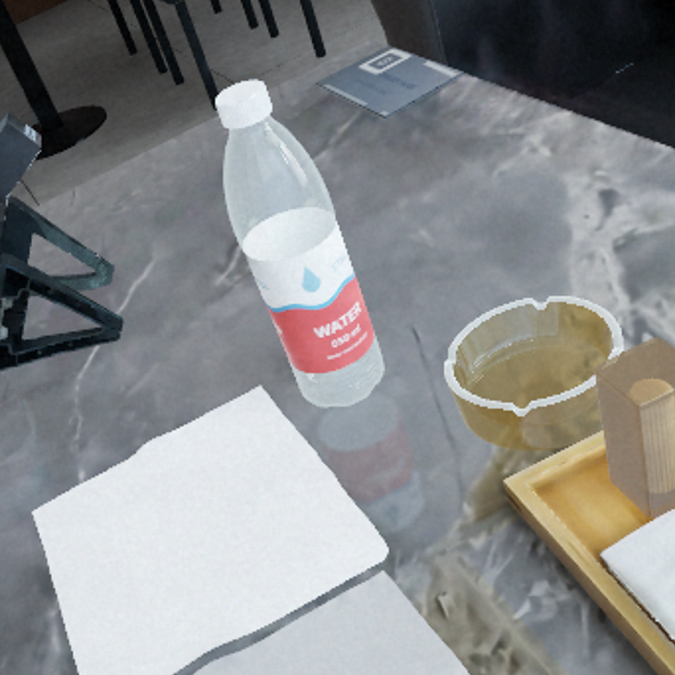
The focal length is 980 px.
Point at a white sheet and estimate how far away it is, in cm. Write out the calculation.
Location: (170, 518)
Endpoints: (61, 611), (329, 468)
Size in the image = sqrt((329 - 61)**2 + (611 - 468)**2) = 304 px
Actual size ~ 19.4 cm
Distance from the camera = focal length * actual size / size in the image = 980 * 19.4 / 304 = 62.5 cm
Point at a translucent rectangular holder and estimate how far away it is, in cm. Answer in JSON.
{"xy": [664, 449], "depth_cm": 48.6}
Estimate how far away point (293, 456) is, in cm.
65.8
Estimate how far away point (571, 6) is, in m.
1.504
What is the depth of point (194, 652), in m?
0.556
